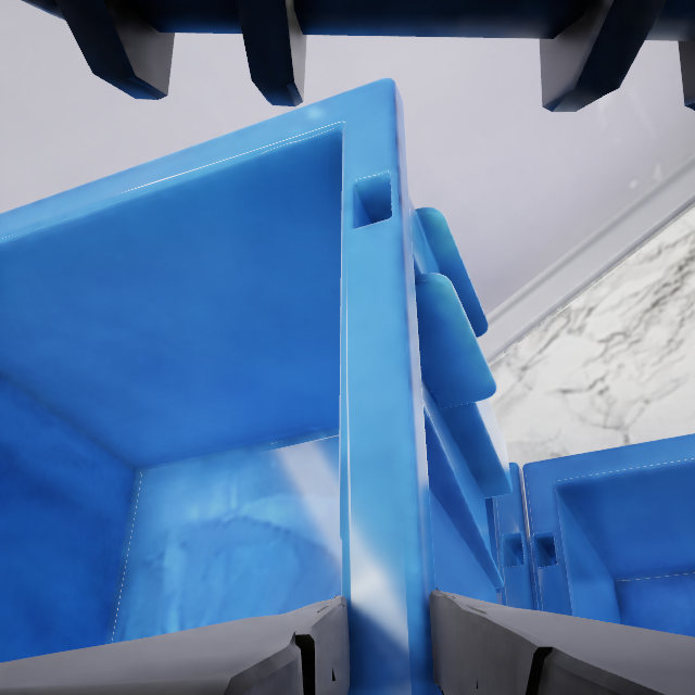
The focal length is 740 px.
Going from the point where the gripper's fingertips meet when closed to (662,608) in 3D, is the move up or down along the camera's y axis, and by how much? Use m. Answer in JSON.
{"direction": "down", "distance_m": 0.080}

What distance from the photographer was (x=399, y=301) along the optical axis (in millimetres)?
118

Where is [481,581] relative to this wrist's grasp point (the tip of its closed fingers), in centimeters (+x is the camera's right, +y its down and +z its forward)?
(2.8, 1.6, 8.0)

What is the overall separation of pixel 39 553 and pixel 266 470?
0.073 m

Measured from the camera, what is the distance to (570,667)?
4.2 centimetres

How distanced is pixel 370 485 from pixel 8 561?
0.150 m

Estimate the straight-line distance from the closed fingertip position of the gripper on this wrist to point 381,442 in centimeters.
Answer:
2.8

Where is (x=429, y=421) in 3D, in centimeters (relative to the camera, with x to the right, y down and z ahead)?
(1.4, 1.3, 13.0)

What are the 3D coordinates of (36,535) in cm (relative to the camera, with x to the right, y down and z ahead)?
(-9.2, 5.5, 21.9)

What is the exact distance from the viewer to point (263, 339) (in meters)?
0.208

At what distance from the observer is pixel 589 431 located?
0.414 metres

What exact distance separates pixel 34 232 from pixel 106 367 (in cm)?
5.5

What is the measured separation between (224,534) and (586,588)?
148 millimetres

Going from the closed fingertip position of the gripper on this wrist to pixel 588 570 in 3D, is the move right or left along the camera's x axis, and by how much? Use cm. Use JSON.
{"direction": "right", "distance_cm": 9.4}

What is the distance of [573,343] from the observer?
0.449m

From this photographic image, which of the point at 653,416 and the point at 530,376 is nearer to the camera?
the point at 653,416

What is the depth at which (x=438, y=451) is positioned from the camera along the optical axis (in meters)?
0.139

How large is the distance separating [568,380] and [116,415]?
0.283 meters

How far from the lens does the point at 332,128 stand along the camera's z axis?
152 millimetres

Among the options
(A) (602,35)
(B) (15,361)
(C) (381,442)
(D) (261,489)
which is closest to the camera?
(A) (602,35)

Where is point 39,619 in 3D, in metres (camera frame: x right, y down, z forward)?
(-0.088, 0.078, 0.213)

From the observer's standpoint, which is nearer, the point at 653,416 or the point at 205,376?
the point at 205,376

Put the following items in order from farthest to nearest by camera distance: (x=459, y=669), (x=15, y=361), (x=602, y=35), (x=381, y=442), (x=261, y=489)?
(x=261, y=489)
(x=15, y=361)
(x=381, y=442)
(x=459, y=669)
(x=602, y=35)

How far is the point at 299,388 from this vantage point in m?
0.228

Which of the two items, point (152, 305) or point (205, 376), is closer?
point (152, 305)

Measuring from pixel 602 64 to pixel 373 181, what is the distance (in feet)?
0.384

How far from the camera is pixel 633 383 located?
1.370 ft
